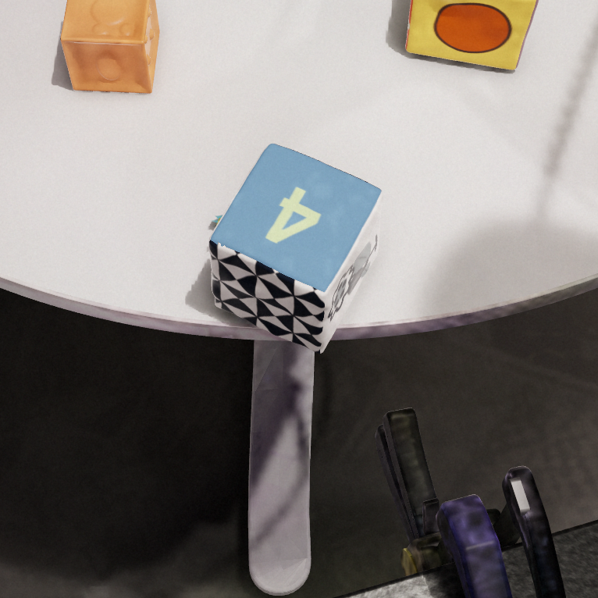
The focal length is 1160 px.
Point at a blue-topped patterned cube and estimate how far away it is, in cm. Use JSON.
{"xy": [299, 202], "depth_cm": 64.8}
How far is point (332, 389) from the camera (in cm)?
148.2
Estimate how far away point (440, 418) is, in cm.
146.2
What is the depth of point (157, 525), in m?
1.40
